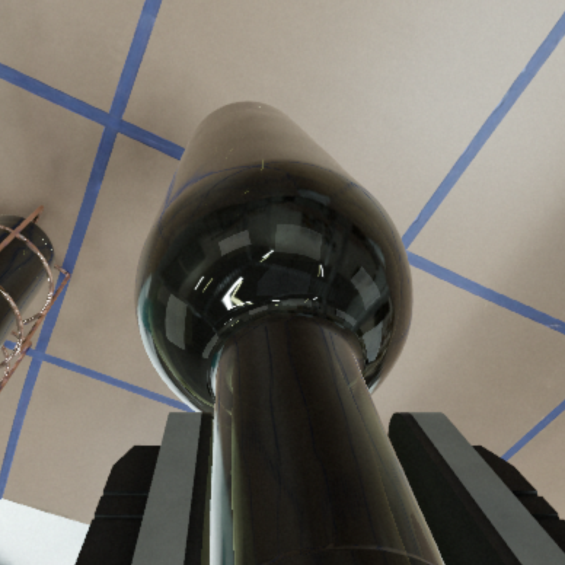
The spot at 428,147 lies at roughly 38 cm from the camera.
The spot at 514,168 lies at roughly 39 cm from the camera.
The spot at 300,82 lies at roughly 35 cm from the camera.
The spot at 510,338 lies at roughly 47 cm from the camera.
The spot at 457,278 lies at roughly 43 cm from the camera.
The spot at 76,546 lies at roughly 73 cm from the camera.
